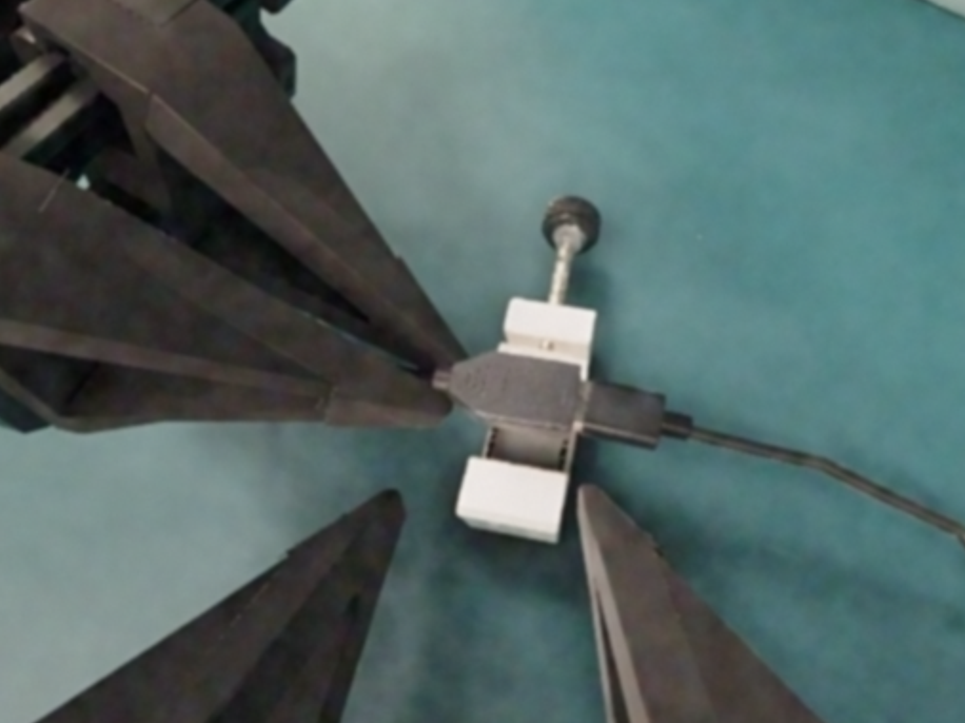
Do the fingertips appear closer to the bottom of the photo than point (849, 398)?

Yes.

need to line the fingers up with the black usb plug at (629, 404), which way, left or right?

That's right.

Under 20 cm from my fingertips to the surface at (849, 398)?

yes

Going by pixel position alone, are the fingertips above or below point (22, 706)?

In the frame, the fingertips are above point (22, 706).

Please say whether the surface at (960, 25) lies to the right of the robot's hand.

yes

